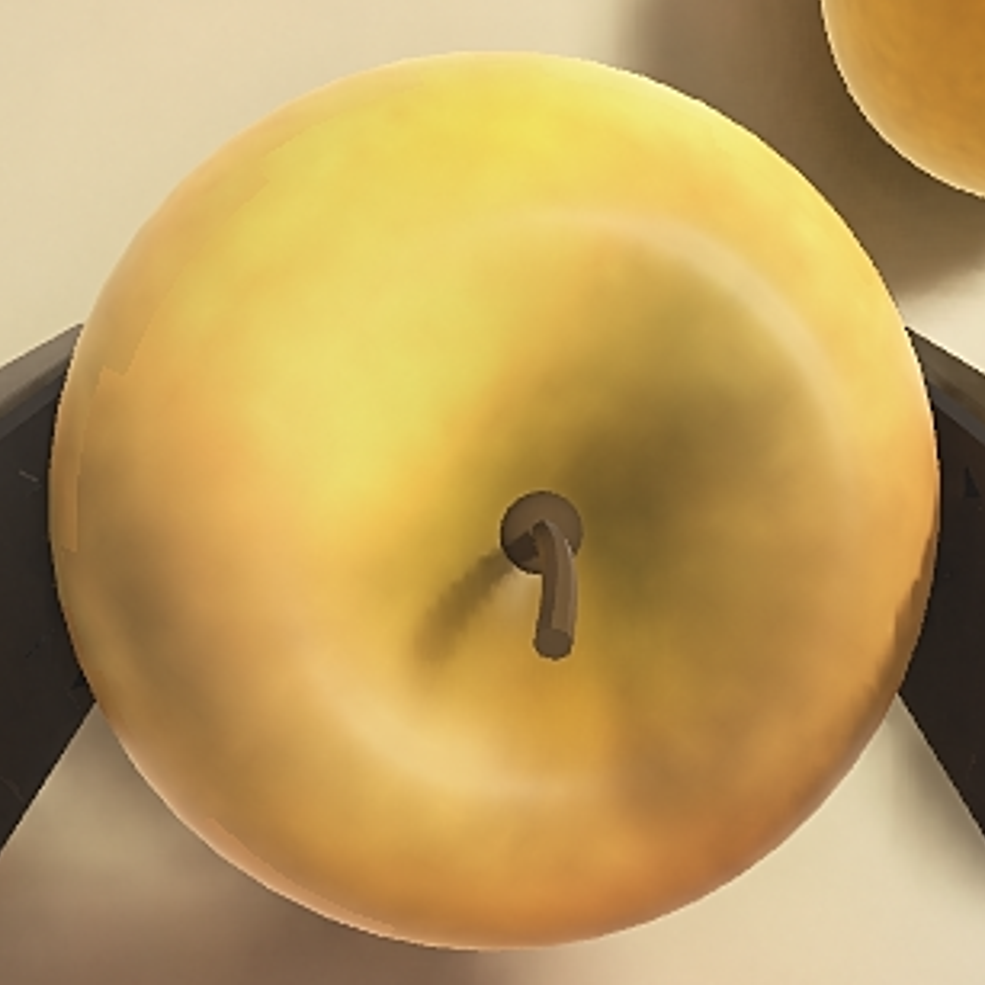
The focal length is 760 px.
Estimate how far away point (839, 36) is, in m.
0.104
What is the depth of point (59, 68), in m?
0.106
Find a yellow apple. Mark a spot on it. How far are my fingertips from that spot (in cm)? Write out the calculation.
Where the fingertips would meet: pixel (503, 445), depth ≈ 7.9 cm
Yellow apple: pixel (601, 553), depth ≈ 5.4 cm
Forward = object depth − fingertip depth = 5.4 − 7.9 = -2.5 cm
Right of the fingertips ≈ 0.8 cm
Down from the fingertips ≈ 1.0 cm
Straight-line distance = √(forward² + right² + down²) = √((-2.5)² + 0.8² + 1.0²) = 2.8 cm
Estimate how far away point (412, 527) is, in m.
0.049
